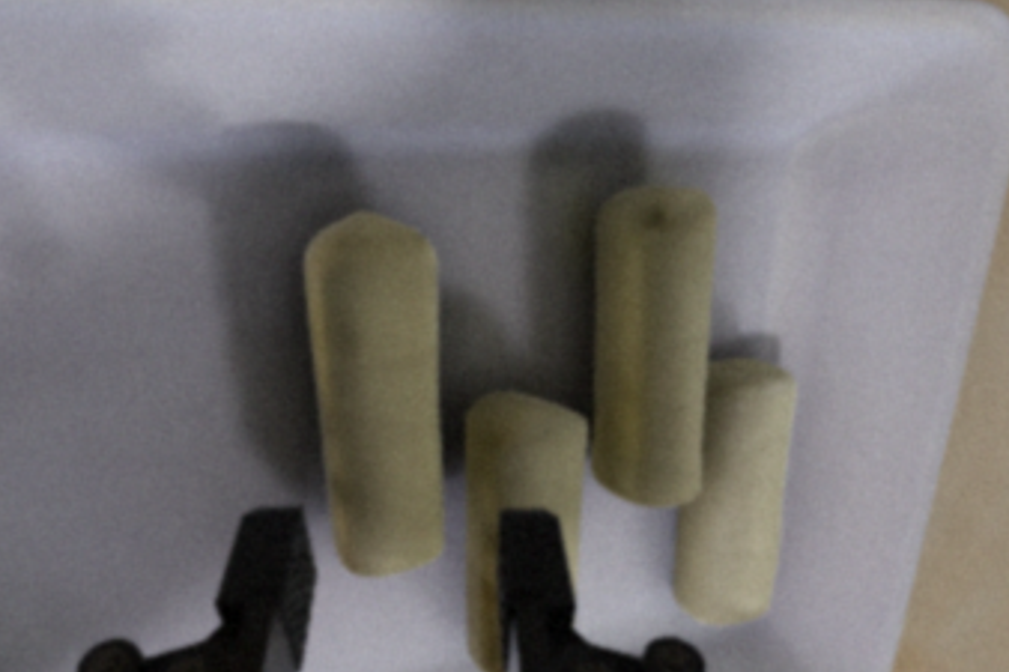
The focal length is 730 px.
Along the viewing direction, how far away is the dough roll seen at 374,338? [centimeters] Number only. 12.7
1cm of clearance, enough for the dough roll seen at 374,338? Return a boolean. False
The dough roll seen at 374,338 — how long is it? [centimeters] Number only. 6.7
